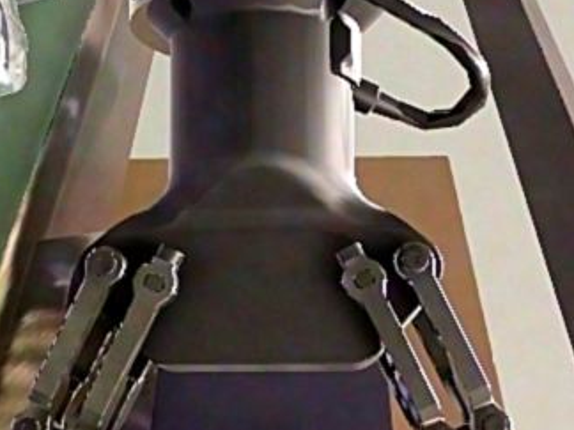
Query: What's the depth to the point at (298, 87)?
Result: roughly 316 mm
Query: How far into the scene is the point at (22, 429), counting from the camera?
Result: roughly 308 mm
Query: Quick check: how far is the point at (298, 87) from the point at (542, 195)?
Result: roughly 1378 mm
